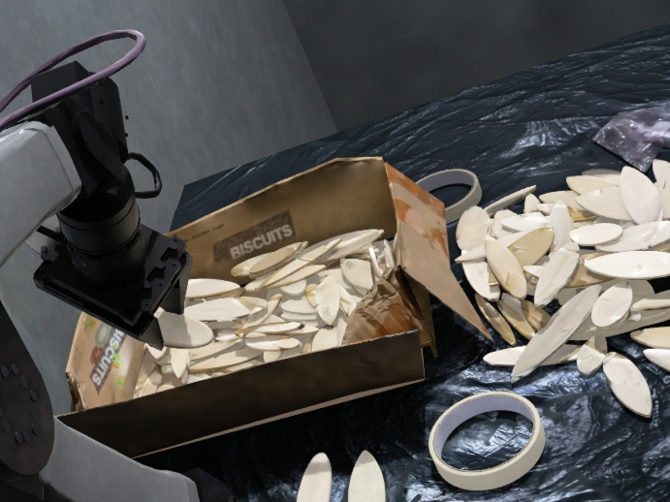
Say the depth of the tape roll @ [474, 193]. Report lengths in cm. A rough figure will do.
Around 111 centimeters.

Between point [93, 130] and point [662, 229], which is further from where the shot was taken?
That's point [662, 229].

the camera and the flat oval slab @ [480, 281] less than 200 centimeters apart?
Yes.

Report the point-to-point distance between the tape roll @ [474, 193] and point [81, 461]. Report lengths in cm. A rough figure will do.
Roughly 68 centimeters.

How far from the camera would you say point [335, 331] is? Report lengths in cm. A rough figure will do.
Maybe 97 centimeters.

What's the distance between the flat oval slab @ [480, 281] and point [101, 217]? Report lengths in cm. A rough figure will do.
My estimate is 41 centimeters.

Taking depth into account, what's the distance between point [93, 130] and point [662, 229]? Report lengths in cm. A rough figure will do.
Best guess: 52 centimeters.

